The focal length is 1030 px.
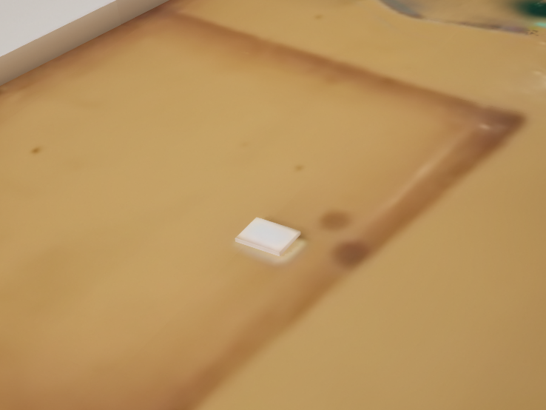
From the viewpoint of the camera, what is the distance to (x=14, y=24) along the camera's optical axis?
0.71 meters

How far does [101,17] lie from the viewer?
718mm

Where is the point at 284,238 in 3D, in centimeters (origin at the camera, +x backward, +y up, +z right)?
(-51.0, -1.7, 0.6)

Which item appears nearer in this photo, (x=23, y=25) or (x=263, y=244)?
(x=263, y=244)

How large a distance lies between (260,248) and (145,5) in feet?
0.98

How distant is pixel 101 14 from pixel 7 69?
3.16 inches

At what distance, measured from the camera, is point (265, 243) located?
0.51 meters

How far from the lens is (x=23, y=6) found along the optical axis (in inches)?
28.81

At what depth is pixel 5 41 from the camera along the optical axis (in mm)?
689

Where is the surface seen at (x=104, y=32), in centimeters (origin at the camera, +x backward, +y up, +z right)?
(-72.5, 12.1, -11.8)

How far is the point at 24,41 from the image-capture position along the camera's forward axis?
0.69 metres

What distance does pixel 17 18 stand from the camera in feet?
2.35

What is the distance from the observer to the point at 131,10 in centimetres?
73.5

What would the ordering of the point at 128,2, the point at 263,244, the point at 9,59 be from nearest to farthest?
the point at 263,244, the point at 9,59, the point at 128,2

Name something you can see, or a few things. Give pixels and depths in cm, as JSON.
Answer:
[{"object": "white rectangular slab", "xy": [264, 241], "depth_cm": 51.0}]

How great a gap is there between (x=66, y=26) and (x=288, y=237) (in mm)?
277

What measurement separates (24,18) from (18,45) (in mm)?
40

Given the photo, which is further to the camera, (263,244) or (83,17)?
(83,17)
